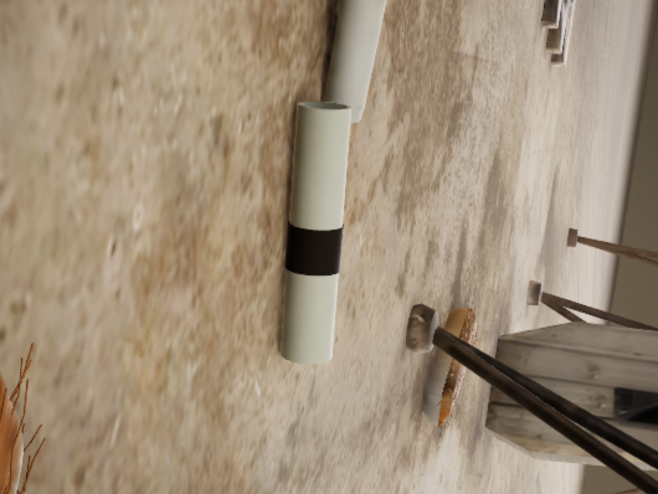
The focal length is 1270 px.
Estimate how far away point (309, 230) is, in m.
0.417
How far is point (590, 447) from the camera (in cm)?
62.8
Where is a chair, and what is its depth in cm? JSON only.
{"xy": [536, 289], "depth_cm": 128.3}
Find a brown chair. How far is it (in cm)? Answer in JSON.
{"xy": [492, 369], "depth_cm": 65.4}
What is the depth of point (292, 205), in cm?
42.1
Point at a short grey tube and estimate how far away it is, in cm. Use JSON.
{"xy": [333, 123], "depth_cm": 40.9}
